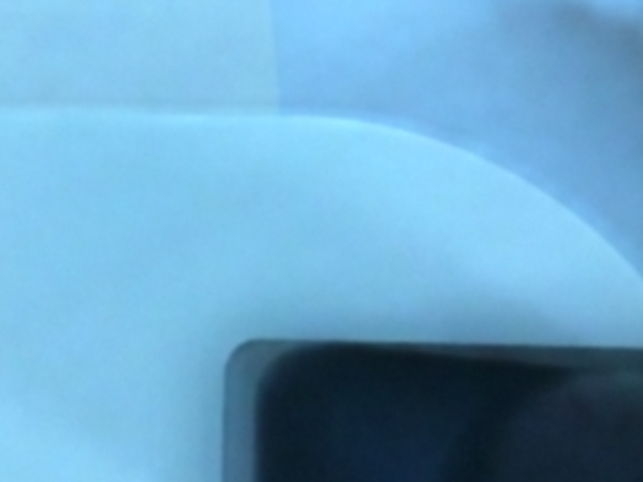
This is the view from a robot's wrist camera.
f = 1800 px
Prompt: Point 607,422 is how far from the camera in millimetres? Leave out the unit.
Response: 32

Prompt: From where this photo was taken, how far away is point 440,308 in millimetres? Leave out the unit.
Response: 66

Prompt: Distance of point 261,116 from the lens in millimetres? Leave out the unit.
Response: 66

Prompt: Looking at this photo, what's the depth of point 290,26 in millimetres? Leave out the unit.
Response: 72

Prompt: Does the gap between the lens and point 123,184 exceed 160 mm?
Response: no

